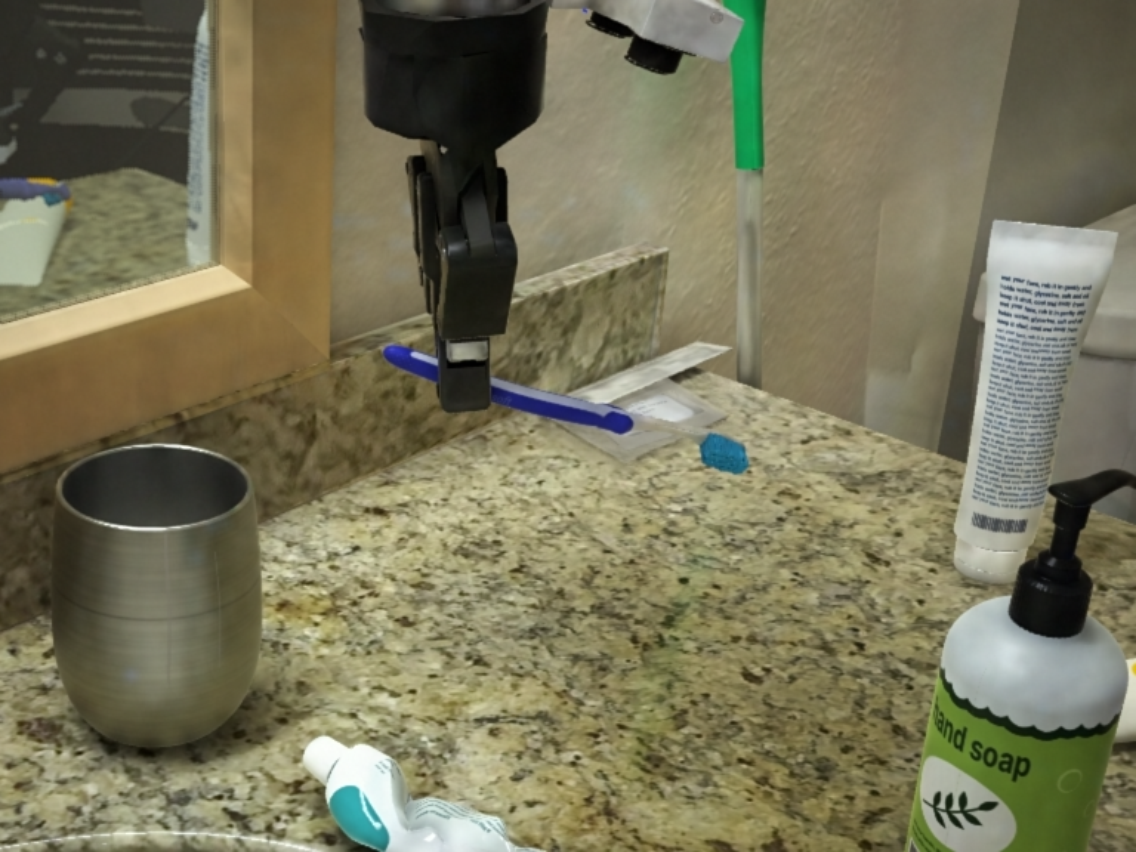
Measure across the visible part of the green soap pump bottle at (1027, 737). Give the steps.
Physical span ~ 6.5 cm
Opposite edges: (928, 718), (1110, 754)
Span in pixels = sqrt((1110 - 928)**2 + (754 - 718)**2) = 186 px
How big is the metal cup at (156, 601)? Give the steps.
Physical span ~ 12.9 cm
Opposite edges: (156, 443), (156, 746)
Span in pixels = 746 - 443 = 303 px
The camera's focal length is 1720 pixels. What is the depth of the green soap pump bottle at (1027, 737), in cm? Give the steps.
Distance = focal length * physical span / span in pixels = 1720 * 6.5 / 186 = 60.1 cm
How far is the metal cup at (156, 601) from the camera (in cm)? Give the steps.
Distance = focal length * physical span / span in pixels = 1720 * 12.9 / 303 = 73.2 cm
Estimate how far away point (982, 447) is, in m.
0.892
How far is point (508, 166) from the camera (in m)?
1.019
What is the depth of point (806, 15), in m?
1.232
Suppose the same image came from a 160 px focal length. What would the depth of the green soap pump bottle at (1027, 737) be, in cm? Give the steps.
Distance = focal length * physical span / span in pixels = 160 * 6.5 / 186 = 5.6 cm
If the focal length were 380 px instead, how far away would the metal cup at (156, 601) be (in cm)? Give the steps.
Distance = focal length * physical span / span in pixels = 380 * 12.9 / 303 = 16.2 cm
